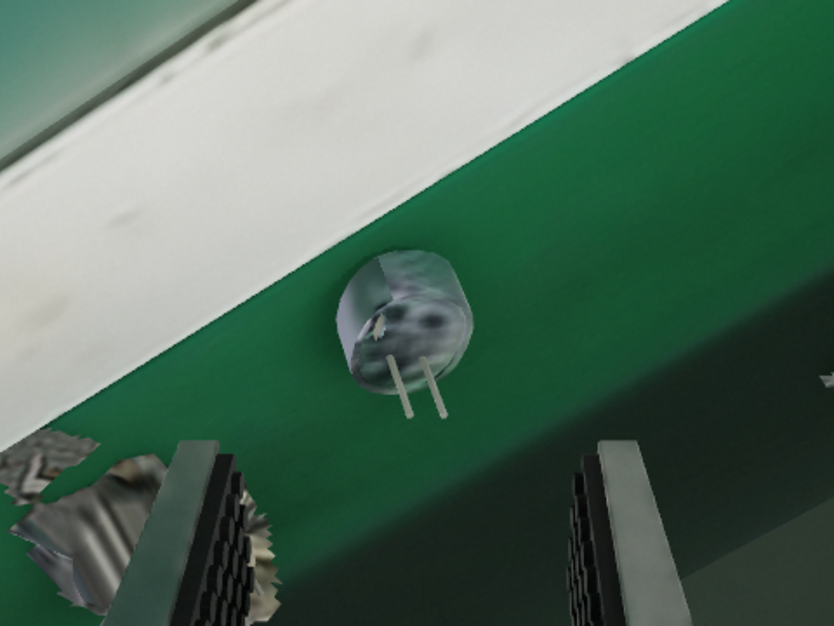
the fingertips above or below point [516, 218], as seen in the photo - below
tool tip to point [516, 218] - 0.102 m
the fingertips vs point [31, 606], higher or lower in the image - higher
